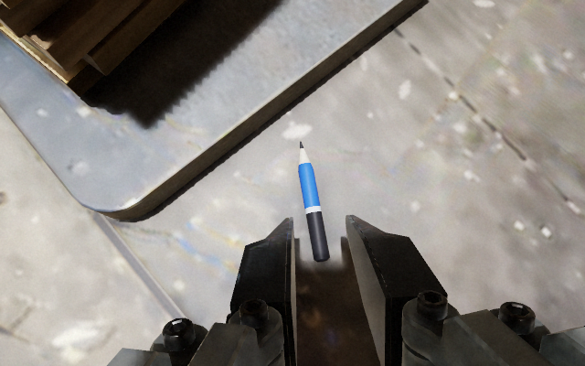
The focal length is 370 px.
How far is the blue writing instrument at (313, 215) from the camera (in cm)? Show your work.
Actual size ≈ 5.8 cm
Opposite edges: (299, 140), (322, 261)
Size in the image = √((322 − 299)² + (261 − 140)²) = 123 px
Depth = focal length × actual size ÷ size in the image = 370 × 5.8 ÷ 123 = 17.4 cm
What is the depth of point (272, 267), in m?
0.087
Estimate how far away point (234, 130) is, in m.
0.162
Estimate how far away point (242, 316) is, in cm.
6.5
